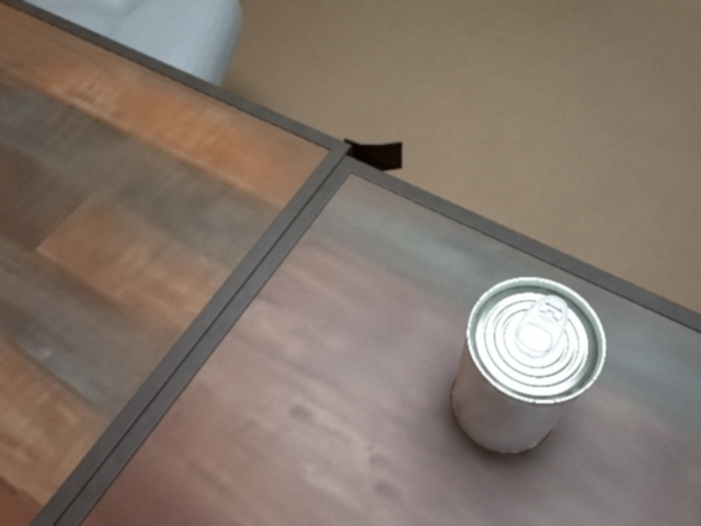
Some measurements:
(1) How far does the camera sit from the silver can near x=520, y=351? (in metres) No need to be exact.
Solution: 0.24 meters
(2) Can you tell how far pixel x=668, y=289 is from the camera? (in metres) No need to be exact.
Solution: 1.14 meters
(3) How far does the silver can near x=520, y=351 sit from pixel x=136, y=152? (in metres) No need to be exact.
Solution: 0.30 meters
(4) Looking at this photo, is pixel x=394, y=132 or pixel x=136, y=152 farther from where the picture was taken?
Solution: pixel x=394, y=132
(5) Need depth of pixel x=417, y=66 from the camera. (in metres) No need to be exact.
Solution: 1.48 meters
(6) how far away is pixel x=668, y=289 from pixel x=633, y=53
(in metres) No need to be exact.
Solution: 0.64 meters
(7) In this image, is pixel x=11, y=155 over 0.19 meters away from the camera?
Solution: yes
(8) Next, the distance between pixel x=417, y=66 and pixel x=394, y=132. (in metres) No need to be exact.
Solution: 0.22 meters
